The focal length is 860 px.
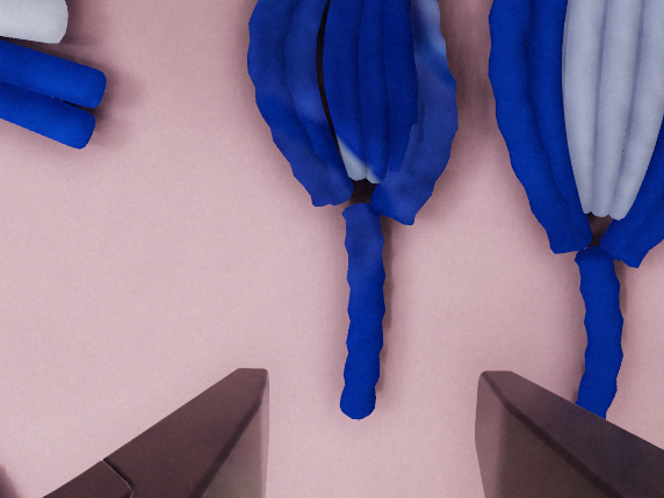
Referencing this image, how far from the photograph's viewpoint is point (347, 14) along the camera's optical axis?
0.394 ft

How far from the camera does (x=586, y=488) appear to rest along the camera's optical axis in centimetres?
7.6

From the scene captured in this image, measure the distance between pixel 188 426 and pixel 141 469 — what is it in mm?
12

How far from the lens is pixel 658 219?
5.16 inches

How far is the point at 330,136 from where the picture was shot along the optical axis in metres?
0.128

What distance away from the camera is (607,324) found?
13.7 cm

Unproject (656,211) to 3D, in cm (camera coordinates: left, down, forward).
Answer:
(-5.0, -0.6, 13.2)

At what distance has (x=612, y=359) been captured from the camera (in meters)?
0.139

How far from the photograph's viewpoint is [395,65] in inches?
4.83

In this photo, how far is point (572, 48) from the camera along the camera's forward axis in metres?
0.124

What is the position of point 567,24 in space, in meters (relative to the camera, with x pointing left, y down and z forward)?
(-0.035, -0.033, 0.125)

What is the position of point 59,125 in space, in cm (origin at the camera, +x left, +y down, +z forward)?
(4.0, -1.8, 12.5)

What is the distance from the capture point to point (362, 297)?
0.135m
